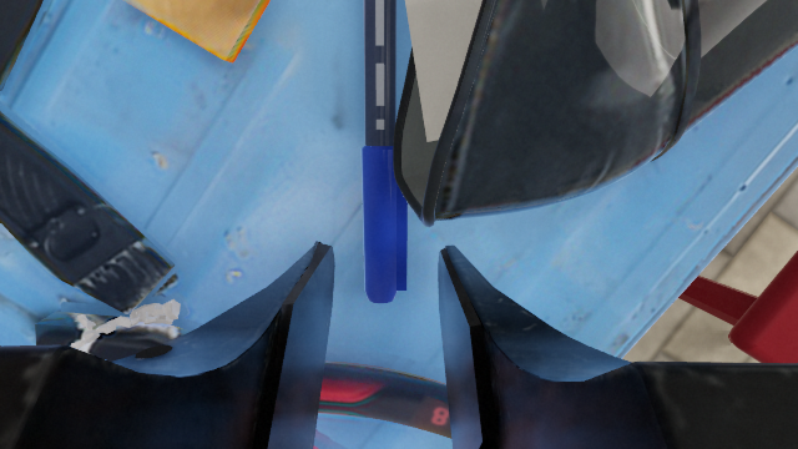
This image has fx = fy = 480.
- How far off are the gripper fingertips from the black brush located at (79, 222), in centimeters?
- Around 9.9 centimeters, I'd say.
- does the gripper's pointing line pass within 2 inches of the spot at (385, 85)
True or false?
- true
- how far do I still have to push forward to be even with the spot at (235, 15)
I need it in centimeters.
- About 5.1 centimeters.
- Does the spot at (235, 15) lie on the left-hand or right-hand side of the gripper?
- I'm going with left.
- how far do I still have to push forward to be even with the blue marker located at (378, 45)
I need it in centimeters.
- About 4.5 centimeters, forward only.
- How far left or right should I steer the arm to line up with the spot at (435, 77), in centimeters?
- Close to 1.5 centimeters to the right.
